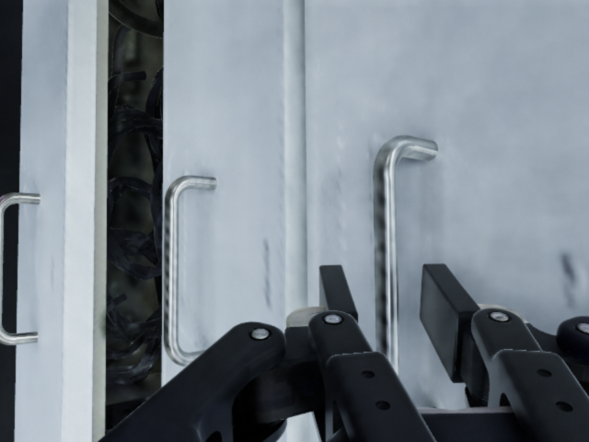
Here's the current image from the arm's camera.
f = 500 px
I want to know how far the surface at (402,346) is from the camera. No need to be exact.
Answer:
20 cm
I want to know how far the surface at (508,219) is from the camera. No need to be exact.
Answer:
17 cm
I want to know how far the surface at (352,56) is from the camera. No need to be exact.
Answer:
22 cm
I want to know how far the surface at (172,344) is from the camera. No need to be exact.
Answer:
27 cm
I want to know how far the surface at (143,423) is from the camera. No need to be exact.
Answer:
9 cm
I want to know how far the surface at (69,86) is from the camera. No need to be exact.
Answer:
31 cm
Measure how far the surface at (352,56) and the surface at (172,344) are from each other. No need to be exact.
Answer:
18 cm
